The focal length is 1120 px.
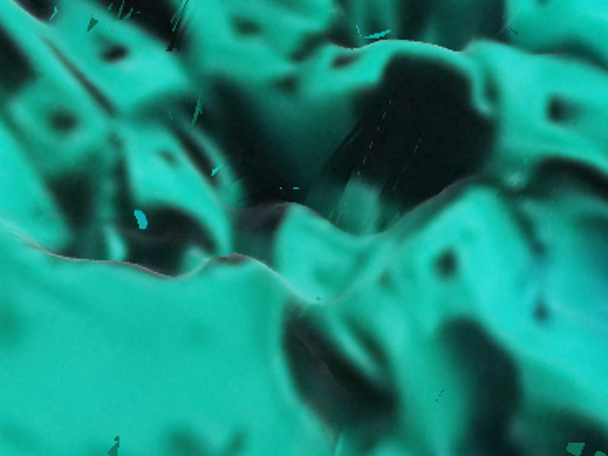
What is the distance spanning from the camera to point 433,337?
24.1 centimetres

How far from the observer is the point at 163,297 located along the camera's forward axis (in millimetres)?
232

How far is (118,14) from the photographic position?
0.918 ft

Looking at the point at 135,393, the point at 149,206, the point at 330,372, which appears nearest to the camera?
the point at 135,393

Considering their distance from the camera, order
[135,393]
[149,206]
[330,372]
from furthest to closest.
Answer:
[149,206], [330,372], [135,393]

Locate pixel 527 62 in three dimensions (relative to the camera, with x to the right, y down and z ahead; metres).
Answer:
(0.055, -0.041, 0.273)

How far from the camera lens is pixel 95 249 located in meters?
0.25

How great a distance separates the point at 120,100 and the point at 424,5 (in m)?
0.09

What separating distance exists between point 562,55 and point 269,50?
0.248 ft

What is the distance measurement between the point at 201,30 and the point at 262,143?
0.123 ft

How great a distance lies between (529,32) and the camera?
0.933ft

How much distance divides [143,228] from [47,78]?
0.140 feet

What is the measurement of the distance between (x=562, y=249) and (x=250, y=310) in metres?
0.08

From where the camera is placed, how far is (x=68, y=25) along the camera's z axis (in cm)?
27.5

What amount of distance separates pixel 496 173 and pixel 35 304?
4.77 inches

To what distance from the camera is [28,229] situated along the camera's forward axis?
234 mm

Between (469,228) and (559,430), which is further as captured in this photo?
(469,228)

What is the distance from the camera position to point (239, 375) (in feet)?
0.73

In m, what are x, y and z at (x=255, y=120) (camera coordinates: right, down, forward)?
(-0.013, -0.029, 0.302)

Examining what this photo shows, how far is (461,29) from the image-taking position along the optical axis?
1.001 feet

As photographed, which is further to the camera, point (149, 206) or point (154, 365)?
point (149, 206)

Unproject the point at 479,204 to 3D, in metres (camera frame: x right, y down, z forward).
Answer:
(0.042, -0.006, 0.268)
